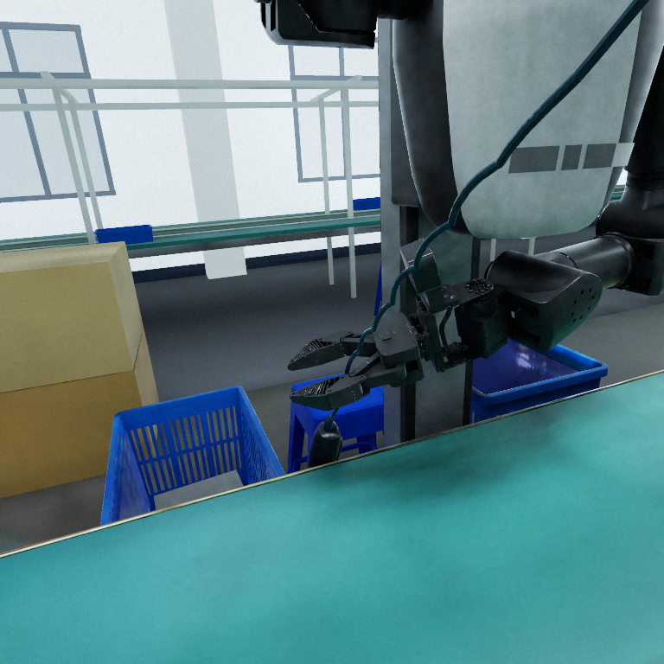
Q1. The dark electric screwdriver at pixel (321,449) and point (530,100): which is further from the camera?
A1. dark electric screwdriver at pixel (321,449)

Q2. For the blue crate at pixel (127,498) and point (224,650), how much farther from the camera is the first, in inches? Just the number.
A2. 31.3

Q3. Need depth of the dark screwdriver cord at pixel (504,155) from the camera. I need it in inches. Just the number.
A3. 9.8

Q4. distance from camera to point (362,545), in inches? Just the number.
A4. 19.4

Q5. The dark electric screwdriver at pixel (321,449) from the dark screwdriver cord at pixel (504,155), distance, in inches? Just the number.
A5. 18.5

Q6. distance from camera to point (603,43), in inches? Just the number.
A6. 7.7

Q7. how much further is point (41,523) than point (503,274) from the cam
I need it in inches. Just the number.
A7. 37.9

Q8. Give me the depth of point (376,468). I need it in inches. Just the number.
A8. 24.3

